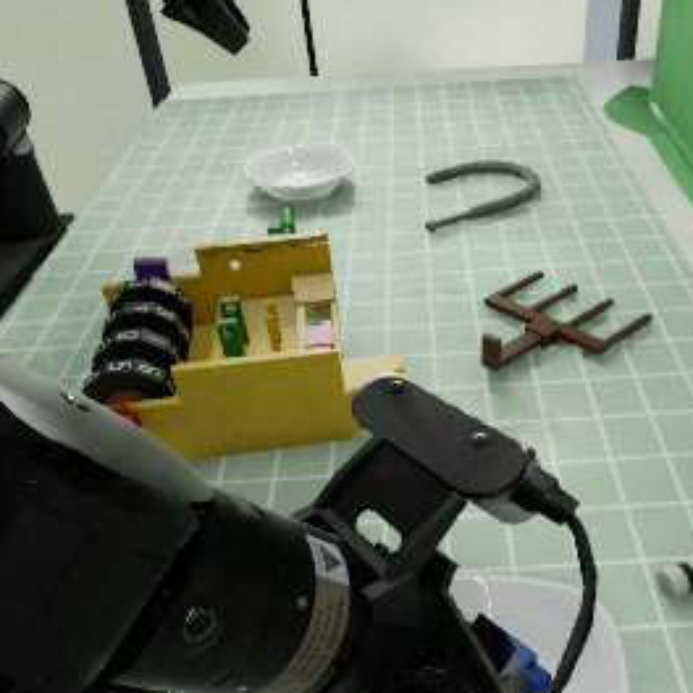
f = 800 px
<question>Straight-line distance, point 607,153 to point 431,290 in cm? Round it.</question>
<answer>About 39 cm.</answer>
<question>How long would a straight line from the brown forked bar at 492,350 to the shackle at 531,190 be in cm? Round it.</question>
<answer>About 34 cm.</answer>
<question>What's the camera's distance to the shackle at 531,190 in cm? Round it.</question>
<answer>About 90 cm.</answer>
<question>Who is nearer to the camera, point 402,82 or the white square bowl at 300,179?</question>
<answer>The white square bowl at 300,179.</answer>
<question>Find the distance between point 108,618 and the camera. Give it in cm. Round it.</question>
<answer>About 18 cm.</answer>
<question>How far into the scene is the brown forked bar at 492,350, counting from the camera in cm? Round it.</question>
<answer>About 62 cm.</answer>
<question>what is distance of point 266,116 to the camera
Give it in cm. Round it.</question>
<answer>About 124 cm.</answer>
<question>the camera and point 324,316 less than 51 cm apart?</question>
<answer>No.</answer>
